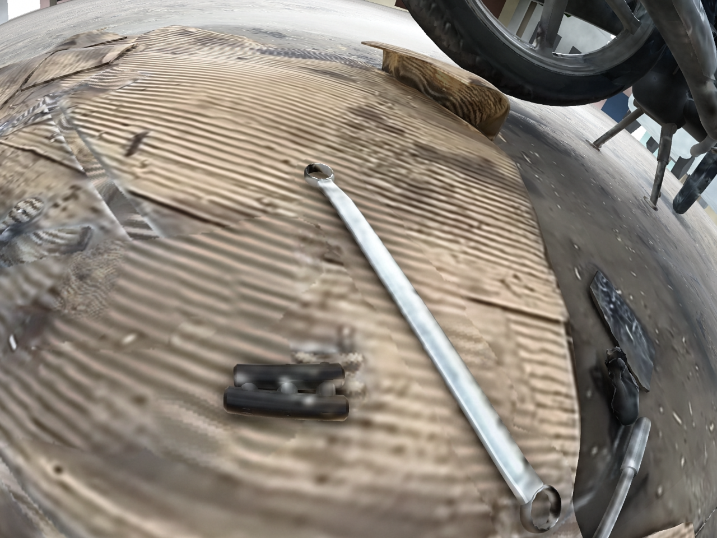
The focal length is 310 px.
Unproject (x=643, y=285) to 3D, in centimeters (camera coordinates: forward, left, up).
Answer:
(24.3, -31.3, -1.8)

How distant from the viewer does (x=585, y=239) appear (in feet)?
0.824

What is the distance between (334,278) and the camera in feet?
0.434

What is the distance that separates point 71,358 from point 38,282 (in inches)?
1.65

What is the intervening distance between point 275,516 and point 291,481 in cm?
1.2

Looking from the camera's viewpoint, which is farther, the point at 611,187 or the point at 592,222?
the point at 611,187

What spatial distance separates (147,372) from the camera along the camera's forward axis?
0.273ft

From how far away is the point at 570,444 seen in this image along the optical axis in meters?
0.104

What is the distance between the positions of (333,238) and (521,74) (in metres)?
0.457

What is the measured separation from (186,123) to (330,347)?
168 millimetres

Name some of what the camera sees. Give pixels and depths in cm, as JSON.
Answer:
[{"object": "slim ring spanner", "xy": [468, 388], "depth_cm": 10.7}, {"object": "flat dark slab", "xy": [641, 356], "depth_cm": 16.1}]

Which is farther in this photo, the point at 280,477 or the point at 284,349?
the point at 284,349

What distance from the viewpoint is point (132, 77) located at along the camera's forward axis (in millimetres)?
190

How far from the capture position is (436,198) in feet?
0.632

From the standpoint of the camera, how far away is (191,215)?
130mm

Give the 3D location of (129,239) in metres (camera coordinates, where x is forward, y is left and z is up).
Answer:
(0.111, 0.100, 0.013)

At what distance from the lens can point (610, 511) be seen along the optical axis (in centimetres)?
7.3

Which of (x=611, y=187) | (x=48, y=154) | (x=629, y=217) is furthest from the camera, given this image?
(x=611, y=187)
